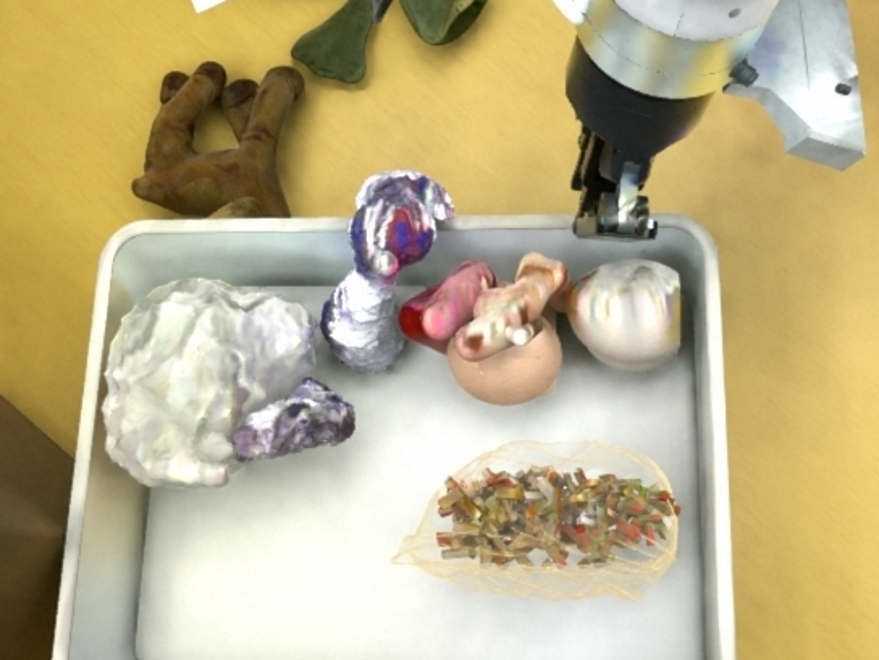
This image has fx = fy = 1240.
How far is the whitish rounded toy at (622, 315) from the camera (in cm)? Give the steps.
Actual span ≈ 6.7 cm
Endpoints: (567, 315), (680, 315)
Span in the image = 680 - 567 = 113 px
Depth = focal length × actual span / span in the image = 1240 × 6.7 / 113 = 73.5 cm
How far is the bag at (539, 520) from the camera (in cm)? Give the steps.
Actual span ≈ 14.1 cm
Endpoints: (421, 520), (676, 520)
Span in the image = 676 - 421 = 255 px
Depth = focal length × actual span / span in the image = 1240 × 14.1 / 255 = 68.6 cm
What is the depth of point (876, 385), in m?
0.867
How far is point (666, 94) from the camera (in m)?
0.573
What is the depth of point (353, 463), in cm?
79.2
